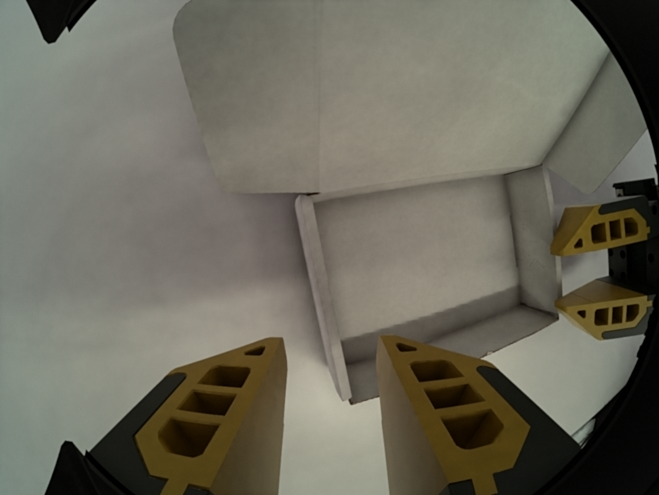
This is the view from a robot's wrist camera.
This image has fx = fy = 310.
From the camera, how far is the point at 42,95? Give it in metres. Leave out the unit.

0.135

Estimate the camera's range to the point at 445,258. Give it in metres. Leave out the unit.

0.184

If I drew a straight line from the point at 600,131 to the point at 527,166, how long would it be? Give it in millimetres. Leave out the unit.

55

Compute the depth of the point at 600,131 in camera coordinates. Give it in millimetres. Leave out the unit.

102

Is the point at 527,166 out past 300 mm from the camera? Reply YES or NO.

NO

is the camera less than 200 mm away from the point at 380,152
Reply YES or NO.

YES

